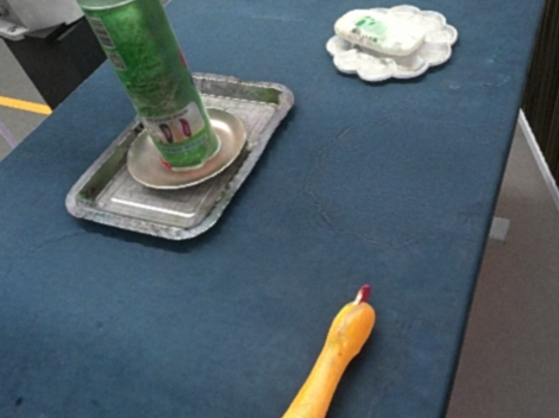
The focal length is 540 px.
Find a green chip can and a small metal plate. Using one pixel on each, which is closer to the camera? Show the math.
Green chip can: pixel (163, 109), depth ~ 55.5 cm
Small metal plate: pixel (145, 162), depth ~ 63.7 cm
Comparison: 55.5 < 63.7
Closer: green chip can
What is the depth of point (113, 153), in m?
0.637
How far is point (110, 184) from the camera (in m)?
0.623
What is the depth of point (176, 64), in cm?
53.9
